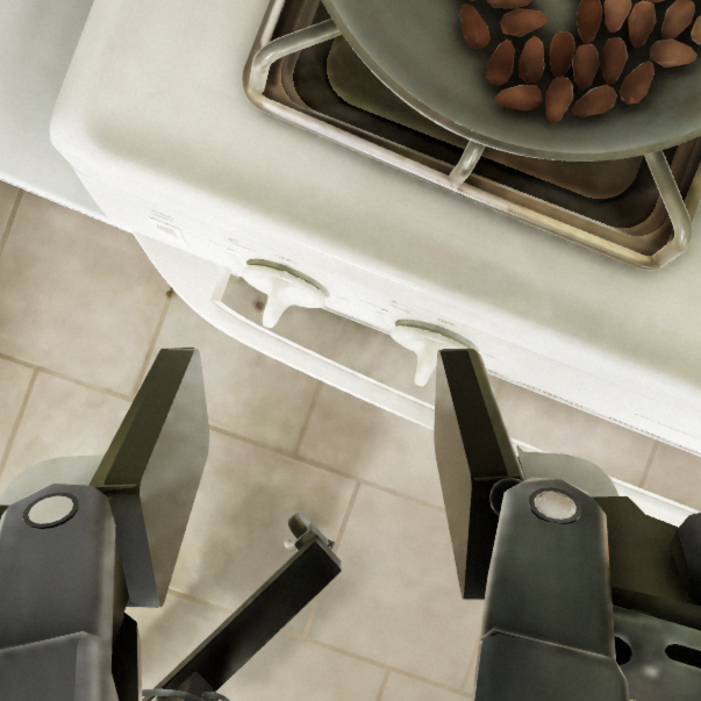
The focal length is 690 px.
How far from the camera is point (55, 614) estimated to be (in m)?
0.065

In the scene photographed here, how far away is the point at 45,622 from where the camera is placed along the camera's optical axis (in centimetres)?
6.4

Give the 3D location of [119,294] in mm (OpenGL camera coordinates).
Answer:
(-412, 100, -1226)

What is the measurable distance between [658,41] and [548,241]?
9.4 cm

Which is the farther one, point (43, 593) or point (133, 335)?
point (133, 335)

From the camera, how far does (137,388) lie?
1.233 m

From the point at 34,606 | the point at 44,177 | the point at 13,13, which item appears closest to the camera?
the point at 34,606

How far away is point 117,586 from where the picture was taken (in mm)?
89

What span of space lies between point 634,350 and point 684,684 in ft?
0.871

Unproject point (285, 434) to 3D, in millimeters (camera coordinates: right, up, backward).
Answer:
(-118, -151, -1243)

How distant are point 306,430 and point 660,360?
0.960 m

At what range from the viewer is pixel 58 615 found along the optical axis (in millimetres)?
65

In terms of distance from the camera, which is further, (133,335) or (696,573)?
(133,335)

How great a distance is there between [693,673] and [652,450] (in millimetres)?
1300

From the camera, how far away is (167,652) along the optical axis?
1.256m

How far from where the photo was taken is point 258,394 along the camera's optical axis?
4.063 ft

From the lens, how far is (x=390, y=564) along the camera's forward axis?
125.7 cm
